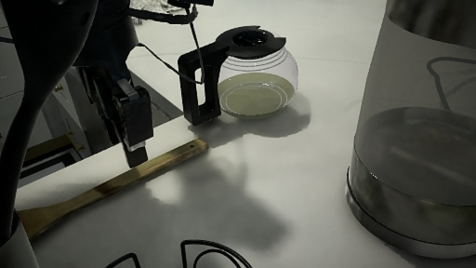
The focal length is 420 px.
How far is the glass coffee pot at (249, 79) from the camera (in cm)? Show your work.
Real size ≈ 16.0 cm
Edges: (179, 80), (297, 67)
Apparent size = √((297 - 179)² + (80 - 67)²) = 119 px
Distance from the camera = focal length × real size / apparent size = 420 × 16.0 / 119 = 56.5 cm
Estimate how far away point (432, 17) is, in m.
0.283
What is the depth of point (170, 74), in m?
0.703
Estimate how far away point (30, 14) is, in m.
0.158
